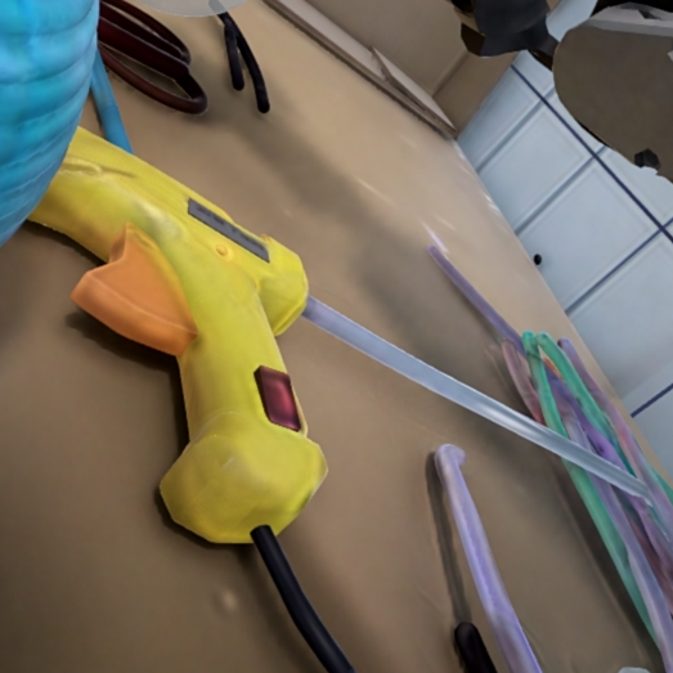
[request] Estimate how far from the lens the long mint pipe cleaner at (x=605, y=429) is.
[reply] 13.1 inches
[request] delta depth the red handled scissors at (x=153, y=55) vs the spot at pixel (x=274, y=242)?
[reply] 3.5 inches
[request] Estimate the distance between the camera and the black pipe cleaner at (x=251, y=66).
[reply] 16.0 inches
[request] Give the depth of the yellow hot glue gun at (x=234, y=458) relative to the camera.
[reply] 5.5 inches
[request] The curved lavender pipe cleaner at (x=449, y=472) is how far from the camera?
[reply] 8.8 inches
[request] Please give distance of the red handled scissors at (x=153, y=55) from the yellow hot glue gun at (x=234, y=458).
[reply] 9.0 inches
